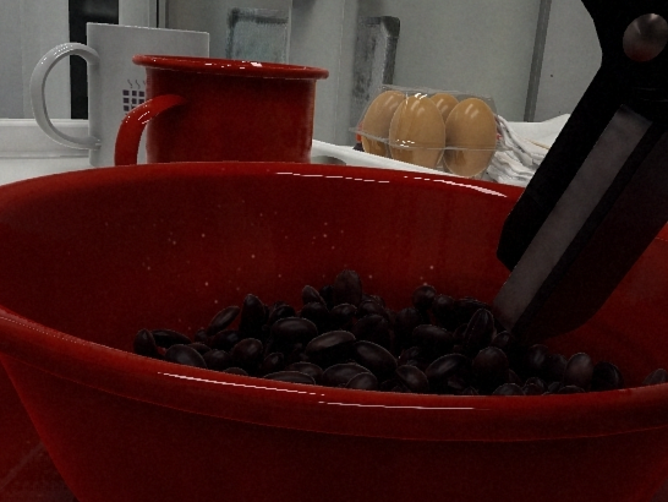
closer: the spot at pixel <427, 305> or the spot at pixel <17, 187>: the spot at pixel <17, 187>
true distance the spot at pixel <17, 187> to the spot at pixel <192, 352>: 53 mm
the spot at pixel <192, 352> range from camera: 162 mm
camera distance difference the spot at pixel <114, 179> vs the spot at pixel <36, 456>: 32 mm
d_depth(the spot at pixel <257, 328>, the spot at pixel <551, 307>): 76 mm
